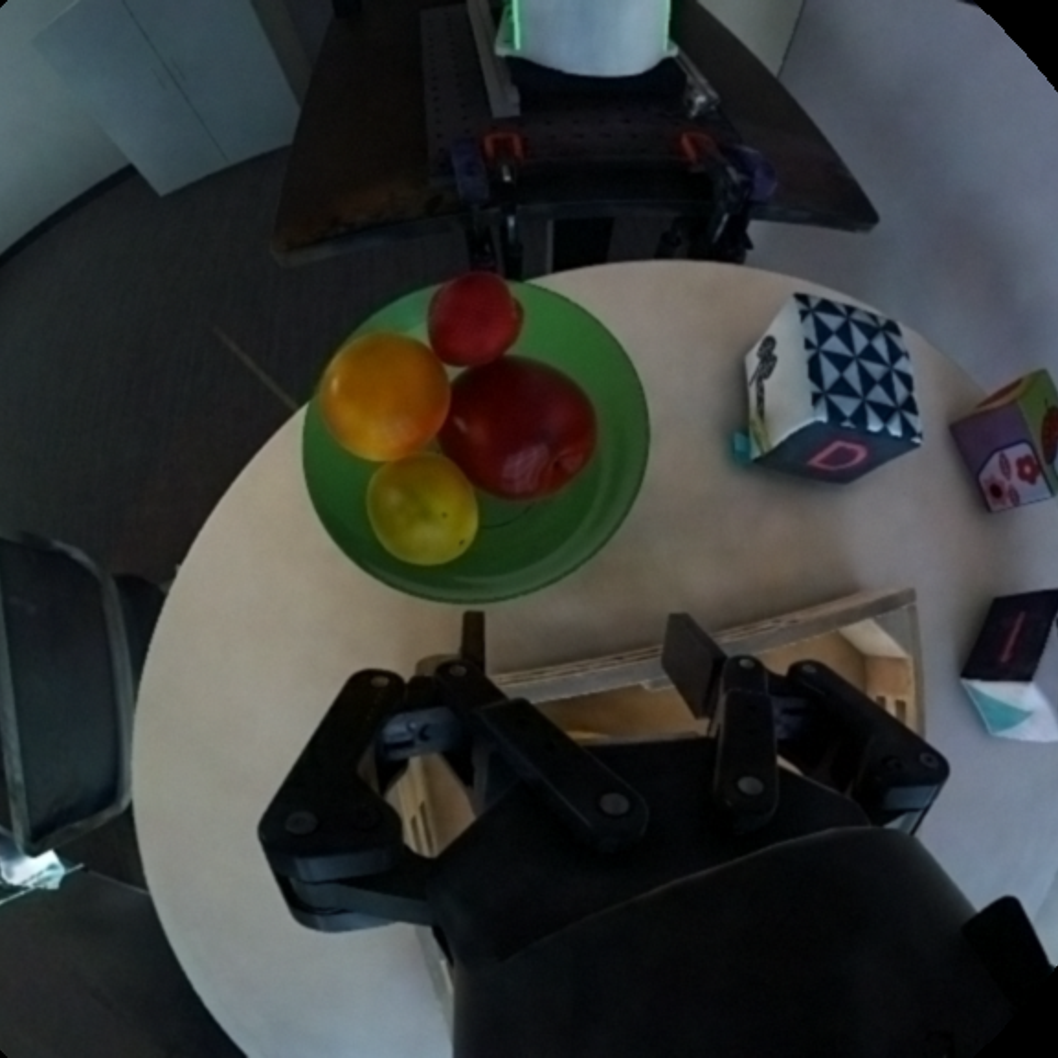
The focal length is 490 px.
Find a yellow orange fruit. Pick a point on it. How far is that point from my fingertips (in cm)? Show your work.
Where the fingertips would meet: at (574, 634), depth ≈ 17.2 cm
Yellow orange fruit: at (388, 379), depth ≈ 19.1 cm
Forward = object depth - fingertip depth = 19.1 - 17.2 = 1.9 cm
Right of the fingertips ≈ -7.1 cm
Down from the fingertips ≈ -9.8 cm
Total distance = √(forward² + right² + down²) = √(1.9² + (-7.1)² + (-9.8)²) = 12.2 cm
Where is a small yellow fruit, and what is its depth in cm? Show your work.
Location: (414, 485)
Opposite edges: (373, 528), (471, 492)
Span in the image = √((471 - 373)² + (528 - 492)²) = 104 px
True span ≈ 4.8 cm
Depth = focal length · true span / span in the image = 490 · 4.8 / 104 = 22.6 cm
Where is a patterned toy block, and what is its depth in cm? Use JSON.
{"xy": [834, 355], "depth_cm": 19.7}
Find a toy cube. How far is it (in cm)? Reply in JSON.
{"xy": [1005, 662], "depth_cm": 19.1}
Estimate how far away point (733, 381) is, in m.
0.29
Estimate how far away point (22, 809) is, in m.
0.33
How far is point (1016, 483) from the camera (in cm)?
20.9
